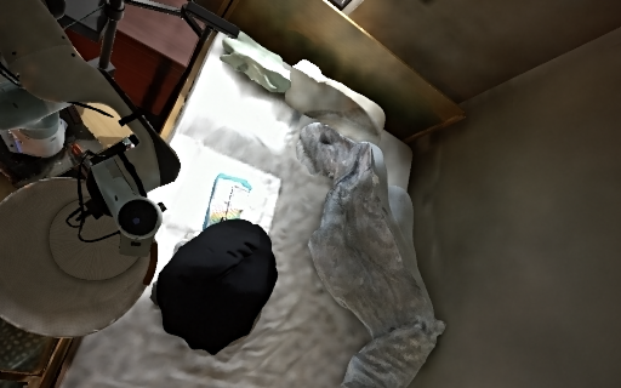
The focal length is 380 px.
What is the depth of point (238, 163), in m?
1.821
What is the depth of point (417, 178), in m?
2.515
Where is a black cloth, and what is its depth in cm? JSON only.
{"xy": [223, 286], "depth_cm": 153.8}
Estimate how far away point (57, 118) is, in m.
1.107
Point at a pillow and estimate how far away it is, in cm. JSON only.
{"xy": [358, 118], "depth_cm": 214.1}
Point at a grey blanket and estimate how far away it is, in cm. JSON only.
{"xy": [364, 277], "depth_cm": 189.7}
